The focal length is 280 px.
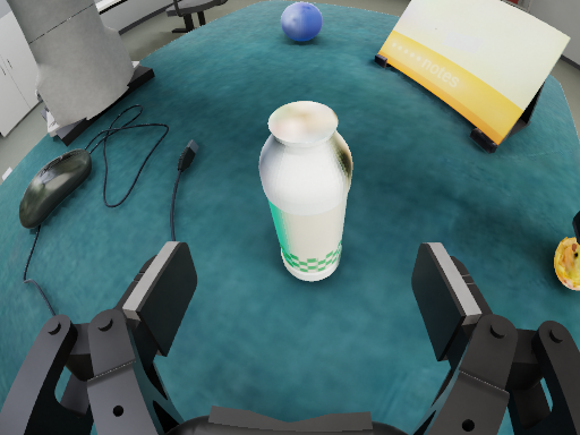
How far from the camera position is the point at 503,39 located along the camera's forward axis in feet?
0.632

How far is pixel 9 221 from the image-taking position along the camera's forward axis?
0.787 ft

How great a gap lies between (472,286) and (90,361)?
0.116m

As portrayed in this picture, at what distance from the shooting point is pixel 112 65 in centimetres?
30.2

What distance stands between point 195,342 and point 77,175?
8.53 inches

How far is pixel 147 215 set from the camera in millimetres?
221

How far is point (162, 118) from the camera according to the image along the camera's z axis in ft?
0.978

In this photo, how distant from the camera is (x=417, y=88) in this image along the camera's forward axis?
297 millimetres

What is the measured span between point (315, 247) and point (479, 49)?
287mm

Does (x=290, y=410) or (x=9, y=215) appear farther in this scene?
(x=9, y=215)

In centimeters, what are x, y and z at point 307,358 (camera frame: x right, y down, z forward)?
(0.9, 8.4, 15.3)

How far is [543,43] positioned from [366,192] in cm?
24.9

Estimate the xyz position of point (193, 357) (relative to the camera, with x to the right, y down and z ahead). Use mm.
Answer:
(-63, 88, 158)

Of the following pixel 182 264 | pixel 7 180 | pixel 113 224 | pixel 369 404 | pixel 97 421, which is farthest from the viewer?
pixel 7 180

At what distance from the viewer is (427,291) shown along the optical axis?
84 mm

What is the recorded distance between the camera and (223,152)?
253mm

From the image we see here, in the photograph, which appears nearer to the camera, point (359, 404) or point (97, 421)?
point (97, 421)
